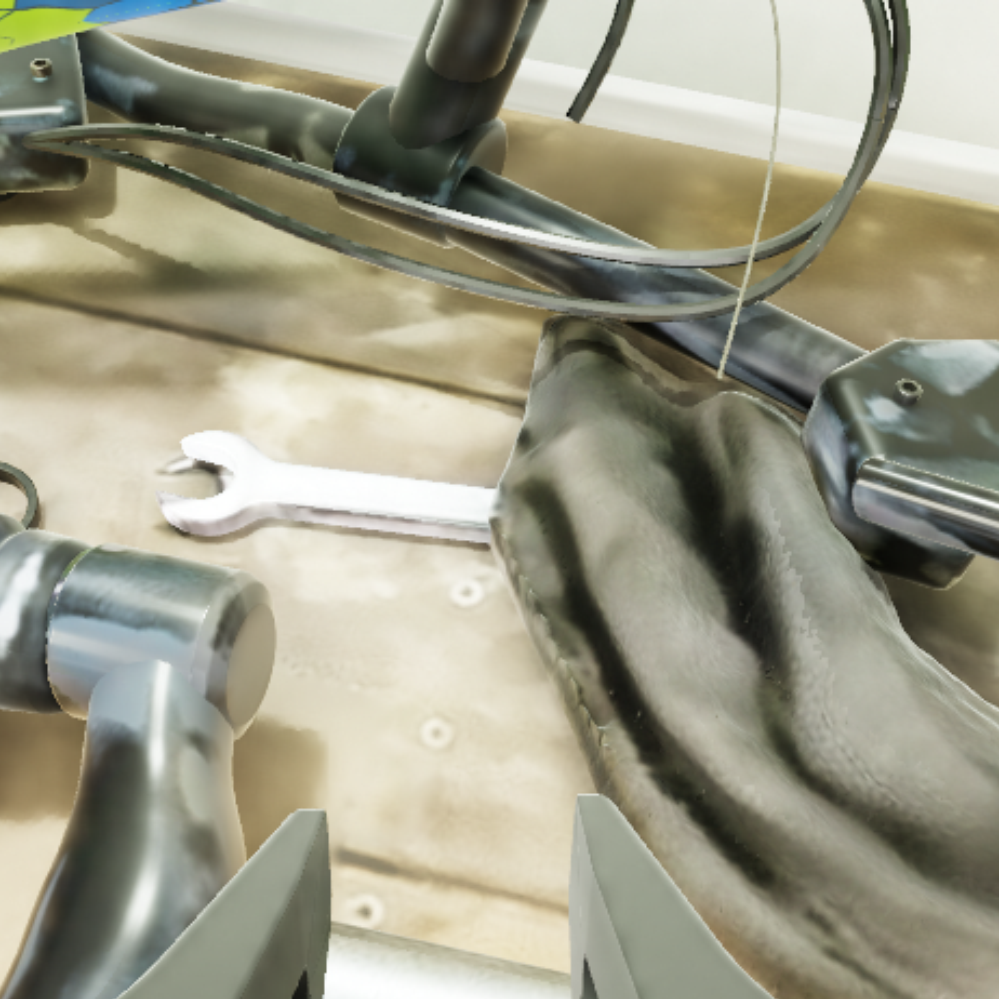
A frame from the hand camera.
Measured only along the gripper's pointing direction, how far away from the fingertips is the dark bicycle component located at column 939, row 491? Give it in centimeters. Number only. 14.0
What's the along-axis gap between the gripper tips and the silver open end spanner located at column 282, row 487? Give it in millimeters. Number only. 188
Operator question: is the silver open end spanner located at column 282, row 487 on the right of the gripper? no
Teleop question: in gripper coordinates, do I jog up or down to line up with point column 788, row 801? down
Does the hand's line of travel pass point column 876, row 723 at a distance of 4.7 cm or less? no
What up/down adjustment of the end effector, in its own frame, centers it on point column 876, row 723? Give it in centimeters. 6.7 down
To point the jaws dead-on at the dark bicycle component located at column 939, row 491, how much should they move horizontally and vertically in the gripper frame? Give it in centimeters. 10.2 right / 3.0 down
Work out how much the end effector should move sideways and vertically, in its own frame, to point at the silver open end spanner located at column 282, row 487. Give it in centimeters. 5.2 left / 5.2 down
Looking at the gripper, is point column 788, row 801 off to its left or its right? right
